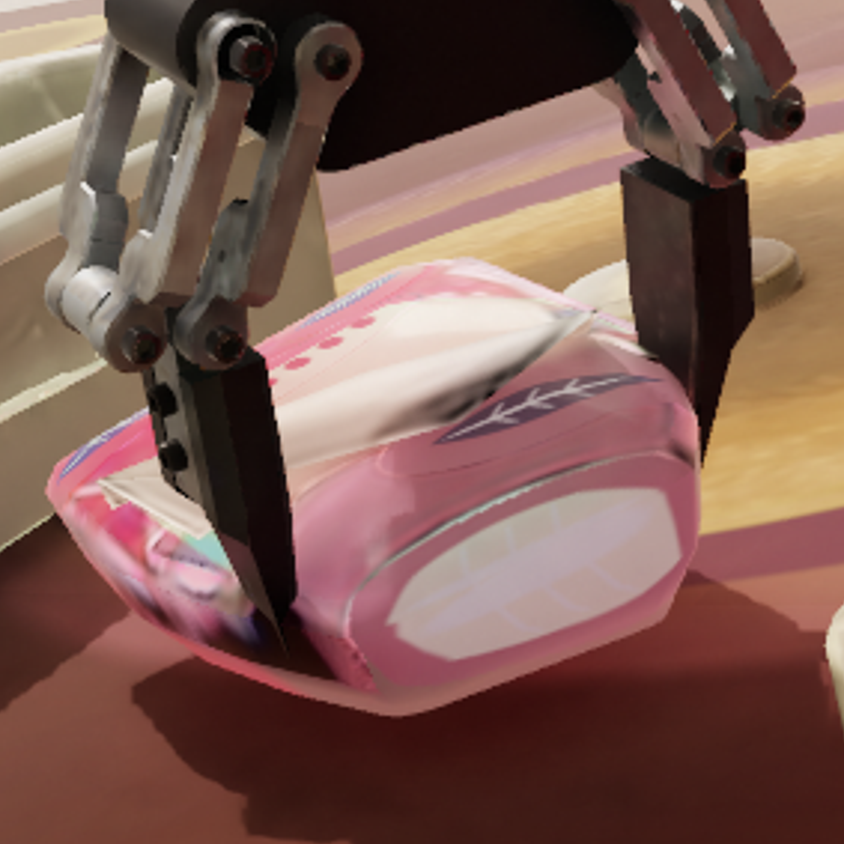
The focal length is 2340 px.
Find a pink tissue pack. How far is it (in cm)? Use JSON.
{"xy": [538, 511], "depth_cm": 37.2}
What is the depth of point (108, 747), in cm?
44.1
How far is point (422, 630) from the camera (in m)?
0.367
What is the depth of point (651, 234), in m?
0.400
